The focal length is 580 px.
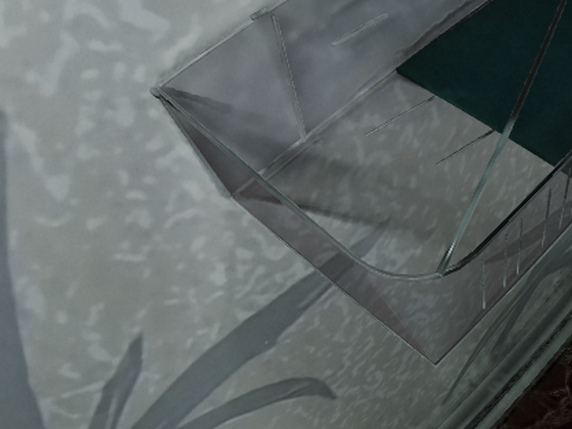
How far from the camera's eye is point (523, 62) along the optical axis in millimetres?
236

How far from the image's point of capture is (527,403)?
458 millimetres

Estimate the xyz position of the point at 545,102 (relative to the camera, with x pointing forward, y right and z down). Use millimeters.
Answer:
(219, 106, -47)

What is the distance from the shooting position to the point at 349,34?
0.229 m

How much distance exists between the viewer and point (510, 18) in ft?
0.839

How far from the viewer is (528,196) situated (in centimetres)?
14.2

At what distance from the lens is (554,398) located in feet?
1.478

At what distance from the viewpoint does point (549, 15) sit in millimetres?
250

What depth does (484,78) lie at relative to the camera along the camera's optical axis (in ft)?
0.773

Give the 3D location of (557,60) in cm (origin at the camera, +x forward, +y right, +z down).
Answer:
(23.1, 12.0, -6.9)
